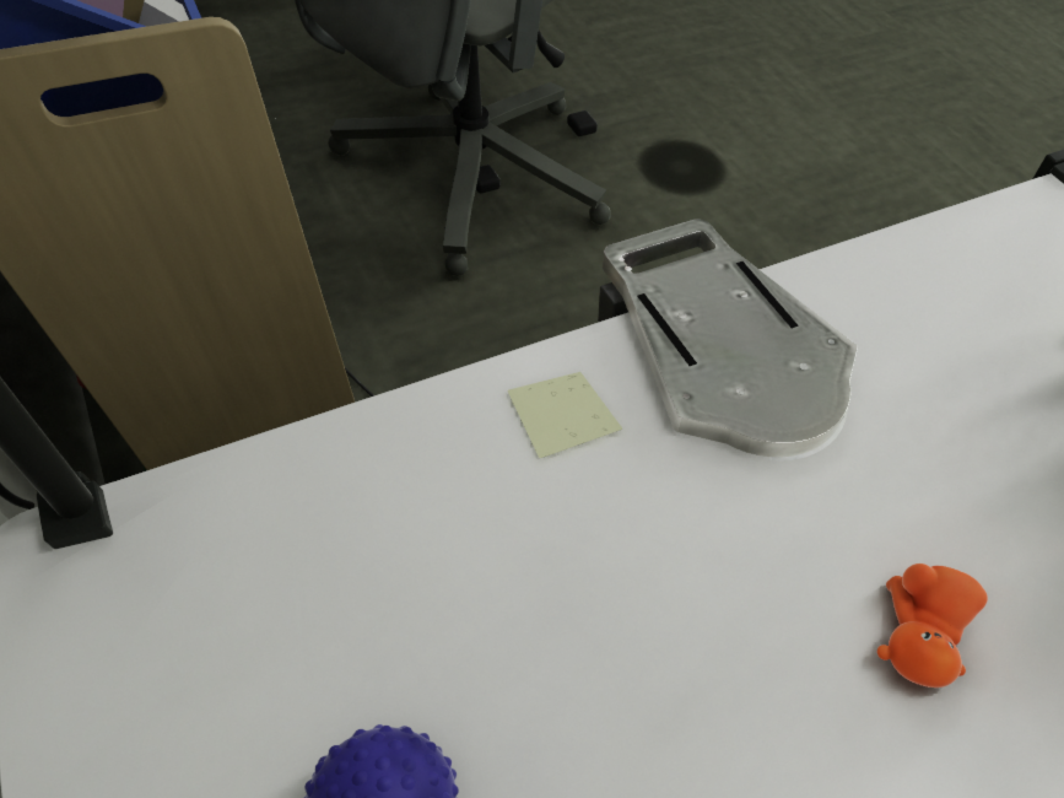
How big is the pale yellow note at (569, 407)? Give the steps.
True span ~ 7.3 cm
Edge pixels: (522, 424), (599, 397)
Span in the image = sqrt((599 - 522)**2 + (424 - 397)**2) = 82 px
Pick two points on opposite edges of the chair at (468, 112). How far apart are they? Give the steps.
True span ~ 61.5 cm
Edge pixels: (332, 151), (560, 86)
Span in the image = sqrt((560 - 332)**2 + (151 - 86)**2) = 237 px
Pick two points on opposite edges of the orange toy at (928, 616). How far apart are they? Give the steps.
True span ~ 8.6 cm
Edge pixels: (909, 680), (944, 566)
Span in the image = sqrt((944 - 909)**2 + (680 - 566)**2) = 119 px
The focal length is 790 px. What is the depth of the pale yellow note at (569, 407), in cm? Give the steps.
Depth = focal length * true span / span in the image = 790 * 7.3 / 82 = 70.3 cm
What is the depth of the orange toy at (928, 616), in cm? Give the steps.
Depth = focal length * true span / span in the image = 790 * 8.6 / 119 = 57.1 cm
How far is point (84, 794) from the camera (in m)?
0.489
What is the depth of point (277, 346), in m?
1.017
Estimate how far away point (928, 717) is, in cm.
56.1
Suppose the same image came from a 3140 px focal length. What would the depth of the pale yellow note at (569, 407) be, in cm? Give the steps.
Depth = focal length * true span / span in the image = 3140 * 7.3 / 82 = 279.5 cm
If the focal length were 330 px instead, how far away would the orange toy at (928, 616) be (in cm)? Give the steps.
Depth = focal length * true span / span in the image = 330 * 8.6 / 119 = 23.8 cm
